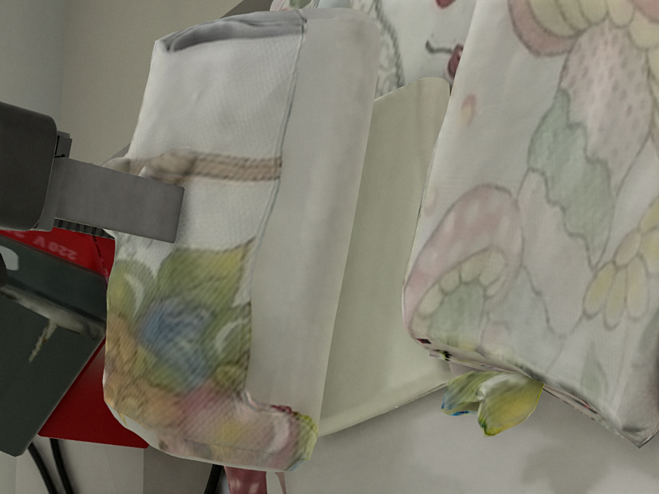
Please identify which of the folded towel at (212, 105) and the black iron cord at (55, 442) is nearest the camera. Reply in plain English.
The folded towel, it seems.
Which of these two is further from the camera: the spot at pixel (232, 215), the spot at pixel (654, 246)? Reply in plain English.
Looks like the spot at pixel (232, 215).
What's the z-distance of the spot at pixel (271, 231) from the camera? Reply in plain English.
Around 56.1 centimetres.
From the camera, how far is the spot at pixel (331, 317)? Reply in plain English.
56.3 centimetres.
What distance is the spot at pixel (273, 276) from the camera at? Reply in plain English.
Around 55.9 centimetres.
the depth at the spot at pixel (630, 451)? Reply in plain English.
Roughly 46.8 centimetres.
Checking: how far is the spot at pixel (232, 204) from my camera right now? Reply in plain English.
Its depth is about 56.6 centimetres.
